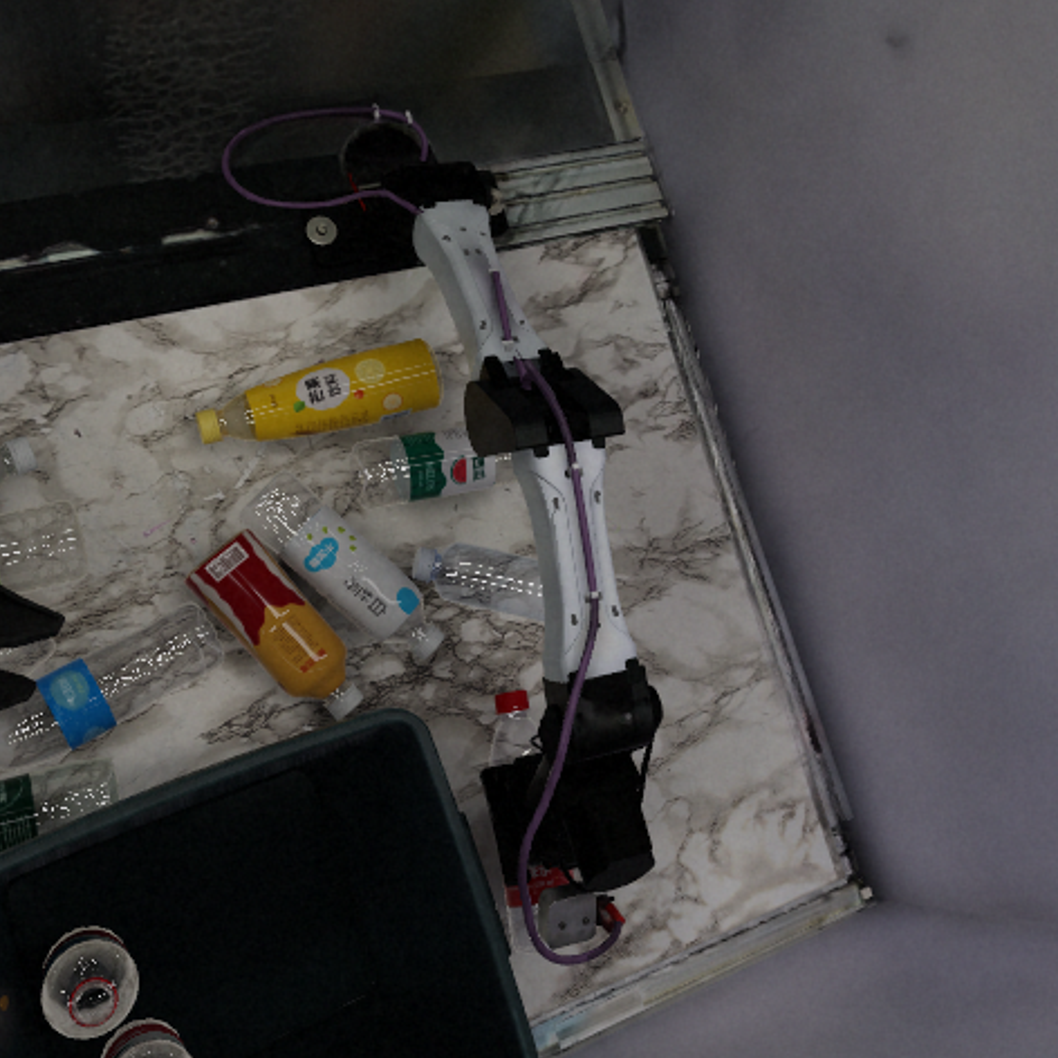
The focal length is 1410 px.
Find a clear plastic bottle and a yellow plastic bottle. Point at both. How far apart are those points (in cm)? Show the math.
Clear plastic bottle: at (93, 680), depth ~ 114.1 cm
Yellow plastic bottle: at (364, 386), depth ~ 128.7 cm
Difference across the image ~ 30.1 cm
Depth difference = 128.7 - 114.1 = 14.6 cm
Total distance = sqrt(difference across the image**2 + depth difference**2) = sqrt(30.1**2 + 14.6**2) = 33.5 cm
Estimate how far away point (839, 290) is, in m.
1.312
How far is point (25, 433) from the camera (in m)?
1.227
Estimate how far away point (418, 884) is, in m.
1.047
